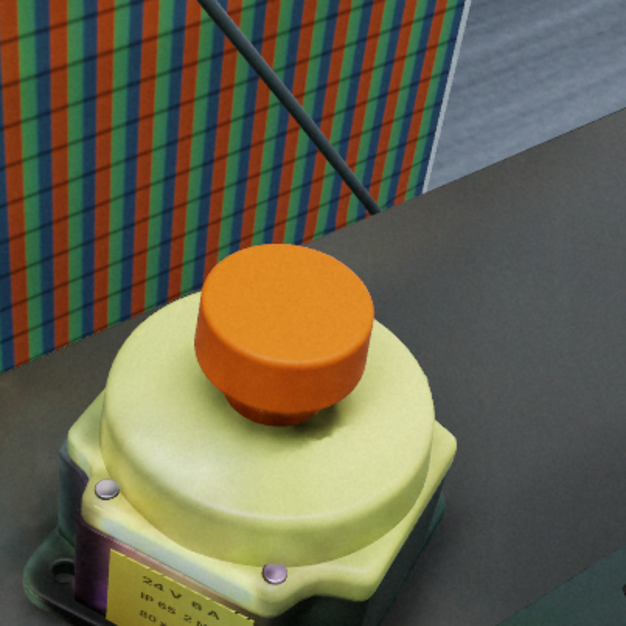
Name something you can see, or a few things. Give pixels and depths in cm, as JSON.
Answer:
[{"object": "yellow stop box", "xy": [292, 427], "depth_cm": 32.0}]

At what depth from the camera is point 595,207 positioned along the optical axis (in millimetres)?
500

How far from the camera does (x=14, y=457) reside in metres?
0.386

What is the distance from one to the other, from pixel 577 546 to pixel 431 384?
6.9cm

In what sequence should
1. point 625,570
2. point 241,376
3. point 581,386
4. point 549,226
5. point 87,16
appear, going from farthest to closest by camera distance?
point 87,16
point 549,226
point 581,386
point 625,570
point 241,376

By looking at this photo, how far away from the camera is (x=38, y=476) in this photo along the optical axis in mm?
382

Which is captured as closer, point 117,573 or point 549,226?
point 117,573

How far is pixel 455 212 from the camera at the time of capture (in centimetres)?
48.8

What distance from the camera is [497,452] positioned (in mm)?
410

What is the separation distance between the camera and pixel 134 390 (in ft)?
1.062

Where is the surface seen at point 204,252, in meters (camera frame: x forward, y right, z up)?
(1.246, -0.096, 0.054)

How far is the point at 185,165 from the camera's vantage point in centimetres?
115.8

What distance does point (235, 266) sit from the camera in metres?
0.315

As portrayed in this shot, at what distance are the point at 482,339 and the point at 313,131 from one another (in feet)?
0.312

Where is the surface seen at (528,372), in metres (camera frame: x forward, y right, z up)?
(0.436, 0.067, -0.018)

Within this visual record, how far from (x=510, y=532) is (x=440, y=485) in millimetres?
47

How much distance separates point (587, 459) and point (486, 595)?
0.204 feet
